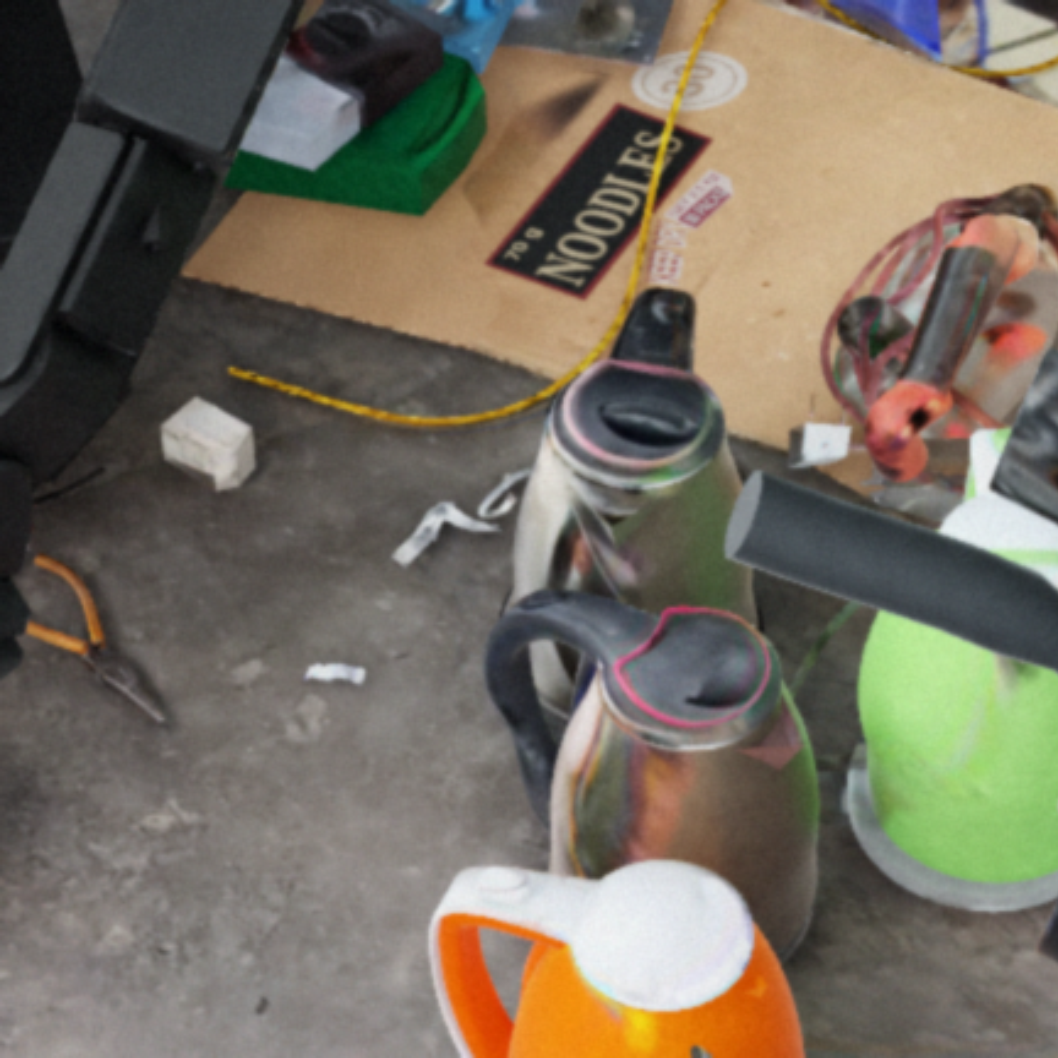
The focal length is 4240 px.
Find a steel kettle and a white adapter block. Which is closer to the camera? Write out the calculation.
Steel kettle: pixel (716, 760), depth ≈ 231.0 cm
White adapter block: pixel (221, 454), depth ≈ 265.4 cm
Compare the depths: 231.0 < 265.4
Closer to the camera: steel kettle
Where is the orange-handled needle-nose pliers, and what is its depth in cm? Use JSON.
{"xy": [101, 664], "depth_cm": 255.8}
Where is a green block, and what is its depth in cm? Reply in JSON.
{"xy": [400, 160], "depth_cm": 282.2}
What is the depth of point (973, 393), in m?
2.668
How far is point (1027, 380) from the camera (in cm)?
268.8
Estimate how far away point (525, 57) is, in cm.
296.3
